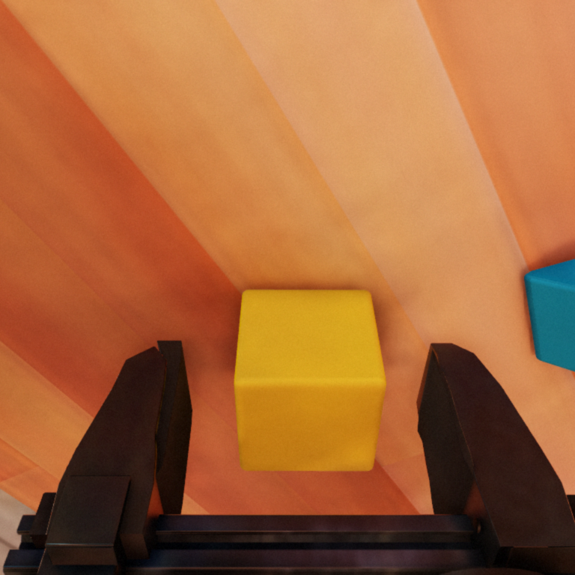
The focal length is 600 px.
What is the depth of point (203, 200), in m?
0.123
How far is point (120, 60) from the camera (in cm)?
10.6
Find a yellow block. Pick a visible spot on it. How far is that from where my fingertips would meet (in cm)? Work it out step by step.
Where the fingertips would meet: pixel (302, 374), depth ≈ 13.8 cm
Yellow block: pixel (287, 418), depth ≈ 12.1 cm
Forward = object depth - fingertip depth = 12.1 - 13.8 = -1.7 cm
Right of the fingertips ≈ -0.4 cm
Down from the fingertips ≈ 0.6 cm
Distance = √(forward² + right² + down²) = √((-1.7)² + (-0.4)² + 0.6²) = 1.8 cm
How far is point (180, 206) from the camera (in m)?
0.124
